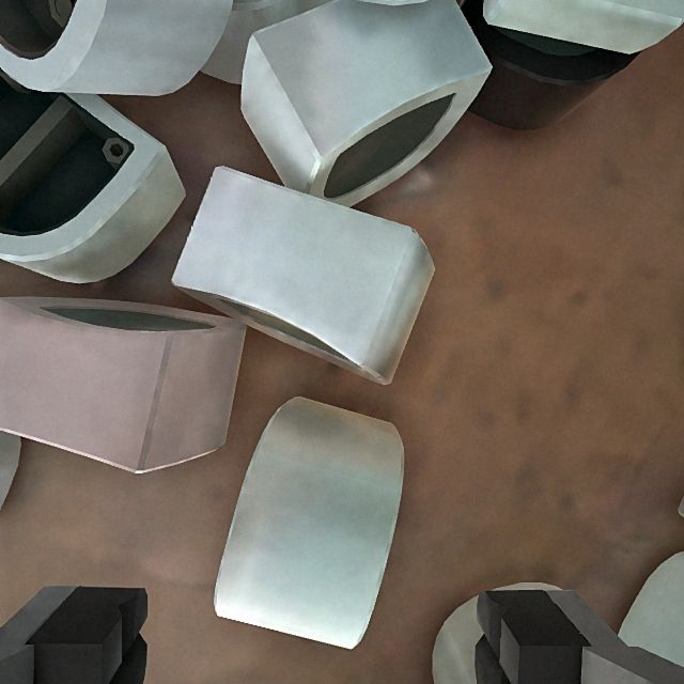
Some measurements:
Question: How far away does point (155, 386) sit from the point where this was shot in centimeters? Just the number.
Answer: 9.1

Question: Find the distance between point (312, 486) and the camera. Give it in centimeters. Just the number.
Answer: 10.0

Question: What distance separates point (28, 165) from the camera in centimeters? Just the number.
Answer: 10.9

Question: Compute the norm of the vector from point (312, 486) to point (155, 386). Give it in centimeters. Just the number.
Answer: 3.5

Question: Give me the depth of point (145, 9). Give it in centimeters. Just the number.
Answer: 8.7

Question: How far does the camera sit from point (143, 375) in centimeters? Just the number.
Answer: 9.2

